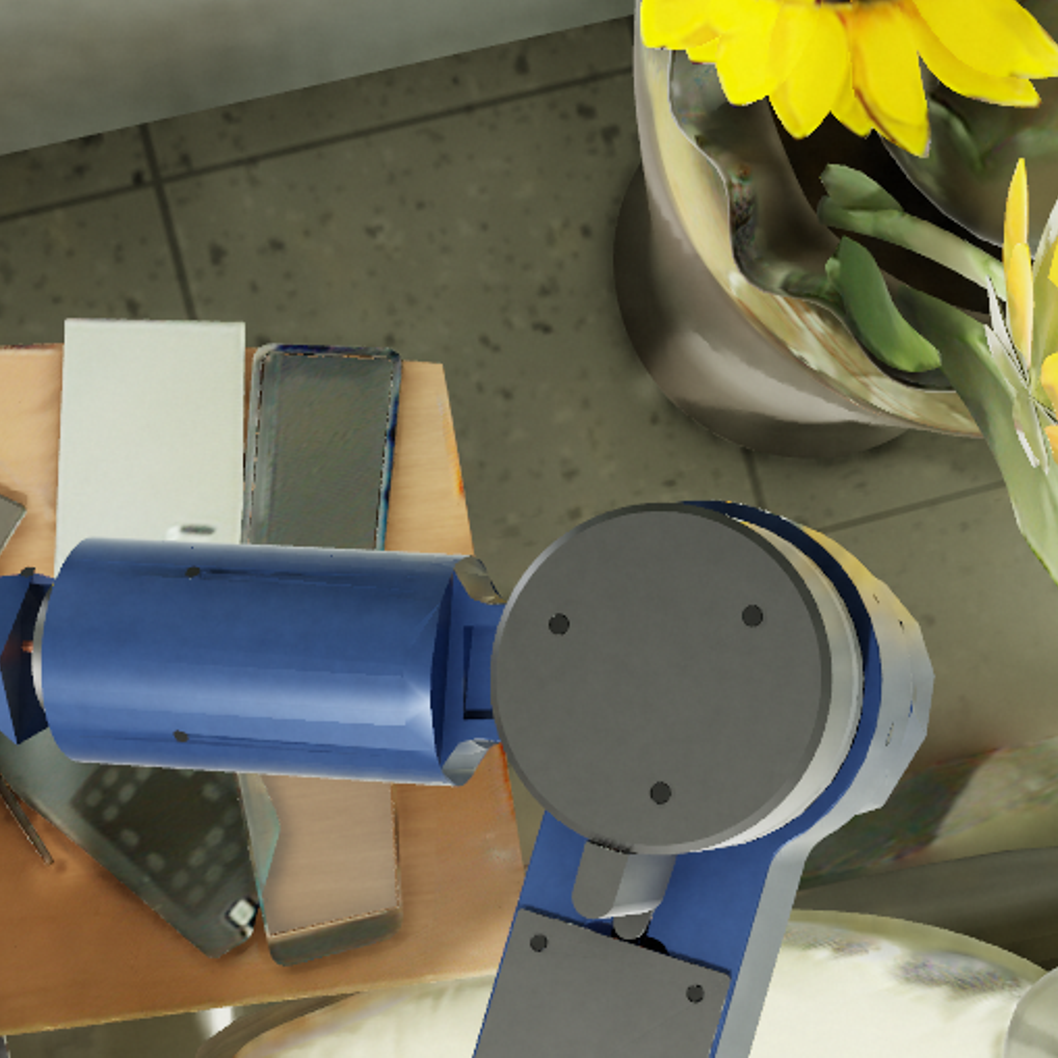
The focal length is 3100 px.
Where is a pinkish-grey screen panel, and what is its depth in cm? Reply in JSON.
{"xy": [296, 863], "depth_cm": 124.7}
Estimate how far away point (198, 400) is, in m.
1.260
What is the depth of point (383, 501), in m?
1.263
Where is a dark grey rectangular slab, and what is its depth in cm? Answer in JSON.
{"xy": [337, 474], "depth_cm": 126.4}
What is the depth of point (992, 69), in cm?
114.3
